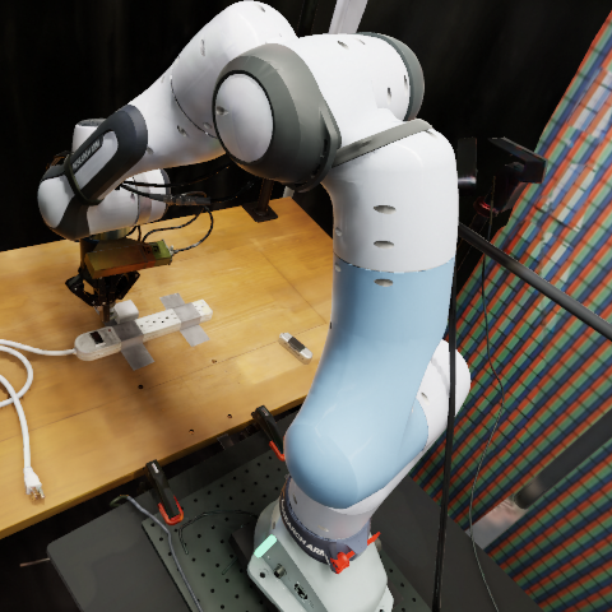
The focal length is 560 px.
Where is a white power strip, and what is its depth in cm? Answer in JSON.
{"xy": [83, 349], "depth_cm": 104.7}
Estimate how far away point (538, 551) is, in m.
1.426
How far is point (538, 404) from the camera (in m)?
1.311
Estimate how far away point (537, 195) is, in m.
1.177
